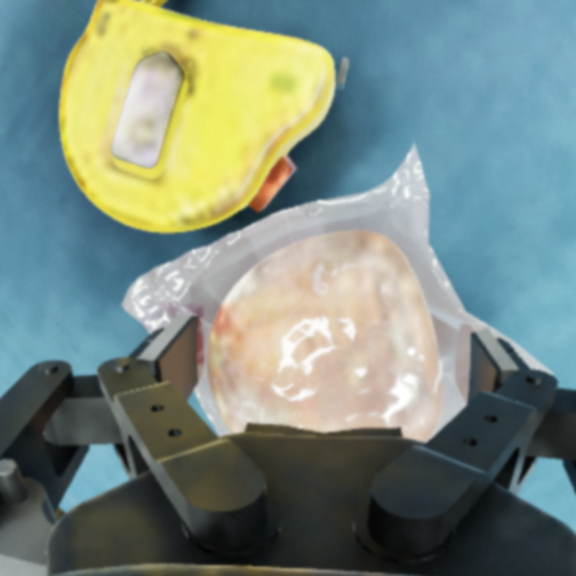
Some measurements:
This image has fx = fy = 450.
- point (488, 233) horizontal side vs hand: Right
- point (431, 202) horizontal side vs hand: Right
- Wrist image vertical direction from the gripper axis for point (488, 233): Up
- Cam-frame end effector up/down to face point (431, 202): Up
